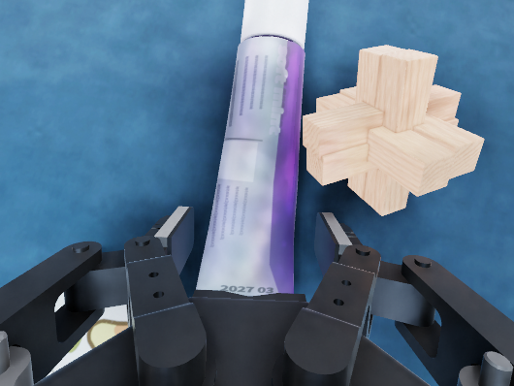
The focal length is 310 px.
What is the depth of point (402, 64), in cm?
10.7
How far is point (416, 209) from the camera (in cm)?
16.5
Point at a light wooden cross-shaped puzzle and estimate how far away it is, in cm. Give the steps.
Position in the image: (369, 127)
Edges: (306, 168), (454, 91)
Apparent span = sqrt((454 - 306)^2 + (168 - 91)^2) = 167 px
Physical span: about 7.2 cm
Depth = focal length * physical span / apparent span = 310 * 7.2 / 167 = 13.4 cm
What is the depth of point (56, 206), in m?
0.164
